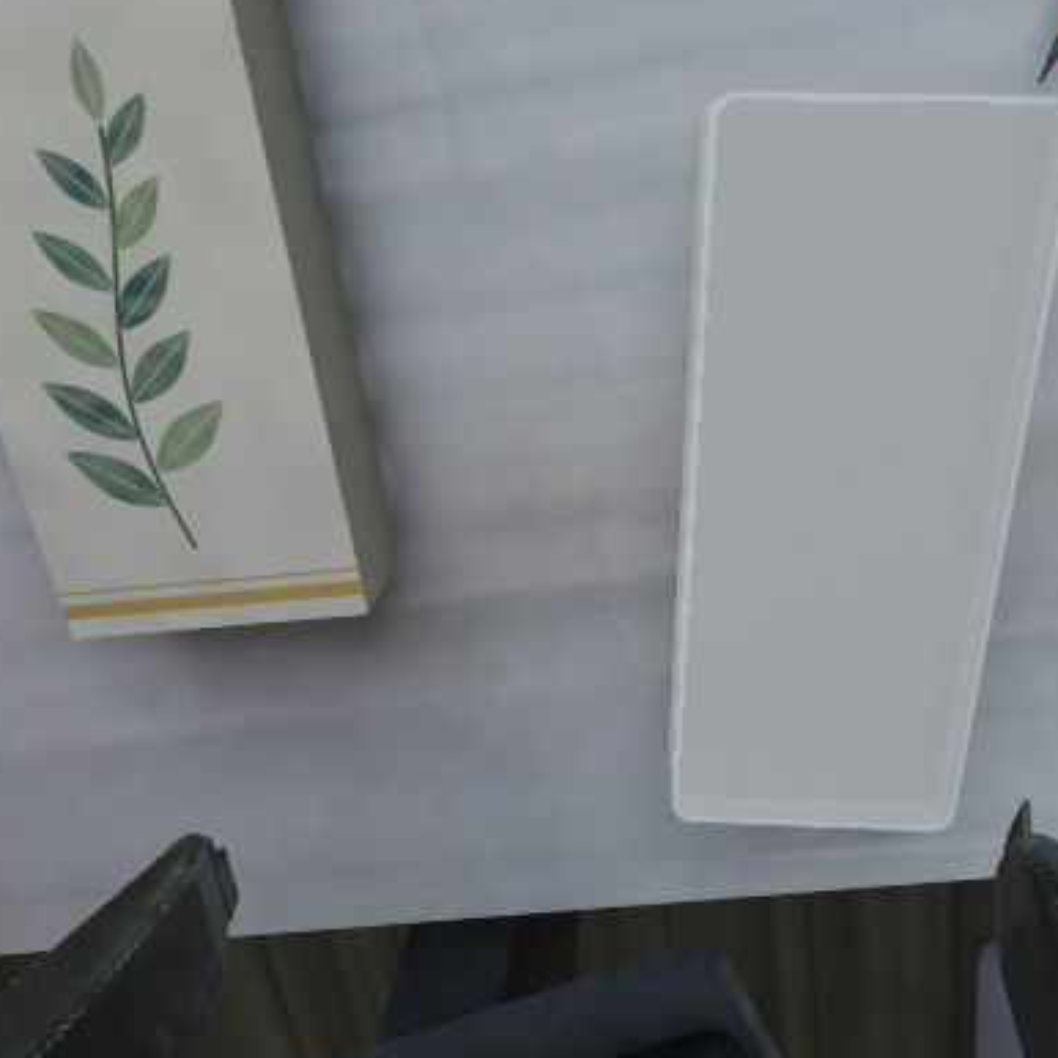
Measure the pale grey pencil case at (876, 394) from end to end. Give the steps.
Physical span ≈ 16.5 cm
Edges: (855, 827), (892, 93)
Span in the image = sqrt((892 - 855)^2 + (827 - 93)^2) = 735 px
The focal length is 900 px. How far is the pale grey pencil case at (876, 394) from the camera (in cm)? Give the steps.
Distance from the camera = focal length * physical span / span in the image = 900 * 16.5 / 735 = 20.2 cm
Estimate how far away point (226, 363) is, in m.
0.18
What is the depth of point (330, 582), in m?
0.20
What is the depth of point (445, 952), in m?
0.34
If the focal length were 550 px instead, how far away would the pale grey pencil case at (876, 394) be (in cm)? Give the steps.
Distance from the camera = focal length * physical span / span in the image = 550 * 16.5 / 735 = 12.3 cm
